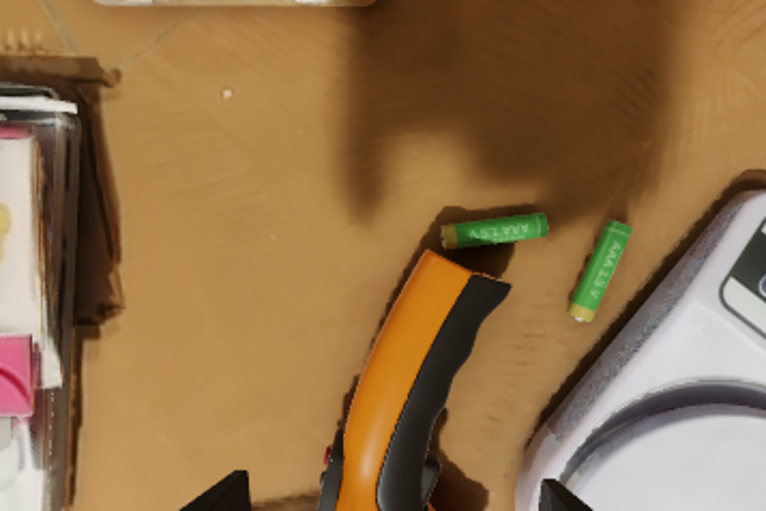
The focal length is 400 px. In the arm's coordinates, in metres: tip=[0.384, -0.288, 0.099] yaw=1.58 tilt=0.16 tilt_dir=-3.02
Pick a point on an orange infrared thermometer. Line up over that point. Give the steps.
Orange infrared thermometer: at (447, 301)
Going straight down, the gripper lands at: (400, 395)
Offset right in the picture ≈ 0.016 m
Offset up in the picture ≈ 0.036 m
Picture right, in the arm's axes = (cos(yaw), sin(yaw)) = (cos(1.58), sin(1.58)) = (-0.009, 1.000)
Picture up, in the arm's axes = (-sin(yaw), cos(yaw)) = (-1.000, -0.009)
Move = offset right × picture right + offset up × picture up = 0.016 × (-0.009, 1.000) + 0.036 × (-1.000, -0.009) = (-0.036, 0.016) m
New position = tip + move = (0.384, -0.288) + (-0.036, 0.016) = (0.348, -0.272) m
Distance to move = √((-0.036)² + 0.016²) = 0.039 m
Already lined up (within 0.02 m)? 0.039 ≥ 0.02, so no
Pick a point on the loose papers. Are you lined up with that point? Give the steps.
Loose papers: at (54, 378)
Going straight down, the gripper lands at: (400, 395)
Offset right in the picture ≈ -0.133 m
Offset up in the picture ≈ 0.001 m
Picture right, in the arm's axes = (cos(yaw), sin(yaw)) = (cos(1.58), sin(1.58)) = (-0.009, 1.000)
Picture up, in the arm's axes = (-sin(yaw), cos(yaw)) = (-1.000, -0.009)
Move = offset right × picture right + offset up × picture up = -0.133 × (-0.009, 1.000) + 0.001 × (-1.000, -0.009) = (0.000, -0.133) m
New position = tip + move = (0.384, -0.288) + (0.000, -0.133) = (0.384, -0.421) m
Distance to move = √(0.000² + (-0.133)²) = 0.133 m
Lined up (within 0.02 m)? 0.133 ≥ 0.02, so no
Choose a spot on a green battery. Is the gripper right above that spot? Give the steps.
Green battery: at (511, 228)
Going straight down, the gripper lands at: (400, 395)
Offset right in the picture ≈ 0.044 m
Offset up in the picture ≈ 0.064 m
Picture right, in the arm's axes = (cos(yaw), sin(yaw)) = (cos(1.58), sin(1.58)) = (-0.009, 1.000)
Picture up, in the arm's axes = (-sin(yaw), cos(yaw)) = (-1.000, -0.009)
Move = offset right × picture right + offset up × picture up = 0.044 × (-0.009, 1.000) + 0.064 × (-1.000, -0.009) = (-0.064, 0.043) m
New position = tip + move = (0.384, -0.288) + (-0.064, 0.043) = (0.320, -0.245) m
Distance to move = √((-0.064)² + 0.043²) = 0.077 m
Lined up (within 0.02 m)? 0.077 ≥ 0.02, so no
